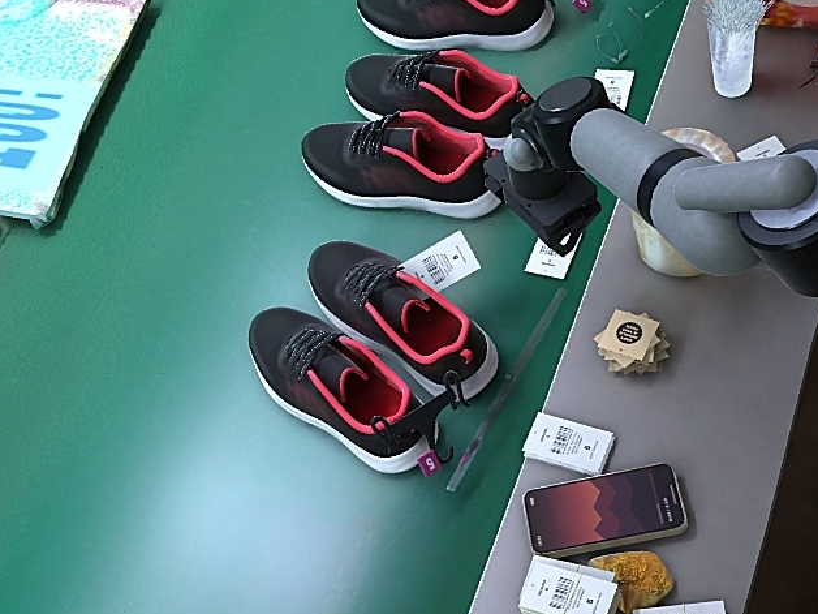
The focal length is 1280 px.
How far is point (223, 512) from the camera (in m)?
1.370
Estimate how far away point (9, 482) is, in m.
1.459
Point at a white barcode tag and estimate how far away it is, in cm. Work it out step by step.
Location: (572, 437)
Edges: (530, 430), (605, 453)
Size in the image = √((605 − 530)² + (453 − 430)²) = 78 px
Real size ≈ 8.0 cm
Distance from the camera = focal length × real size / size in the image = 1280 × 8.0 / 78 = 131.3 cm
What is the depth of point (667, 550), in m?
1.207
